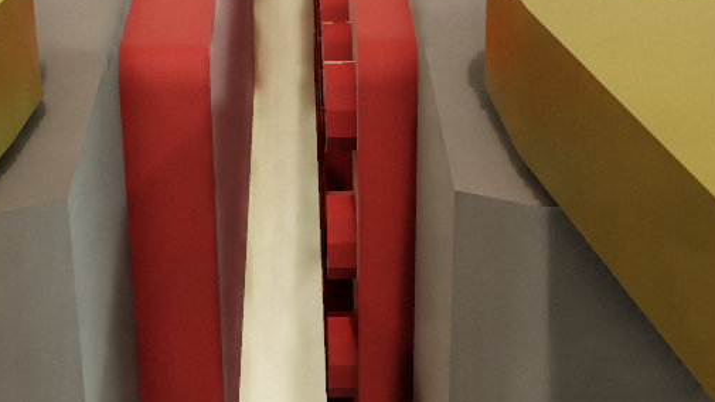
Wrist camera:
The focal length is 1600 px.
Input: is the surface at (164, 3) closer than 0.028 metres to the camera
Output: No.
Input: Give the depth of the surface at (146, 350) relative to the camera. Answer in m.
Output: 0.057
Input: In this photo, does the surface at (82, 29) lie less than 0.03 metres from the point the shot was taken from?
Output: No.
